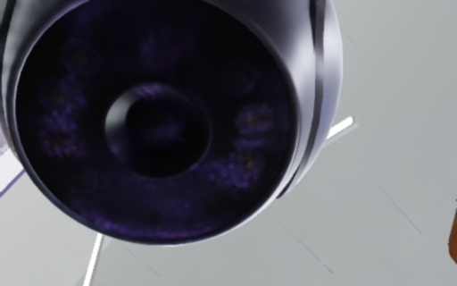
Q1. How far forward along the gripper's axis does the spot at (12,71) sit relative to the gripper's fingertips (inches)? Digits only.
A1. 2.1

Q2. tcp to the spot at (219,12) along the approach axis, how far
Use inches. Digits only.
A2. 1.9

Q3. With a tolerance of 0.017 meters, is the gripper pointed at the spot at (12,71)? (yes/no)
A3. no

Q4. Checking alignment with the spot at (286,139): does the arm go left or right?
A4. right

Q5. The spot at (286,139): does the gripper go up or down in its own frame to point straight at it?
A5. down

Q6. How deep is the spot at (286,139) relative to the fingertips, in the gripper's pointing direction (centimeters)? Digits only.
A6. 5.1

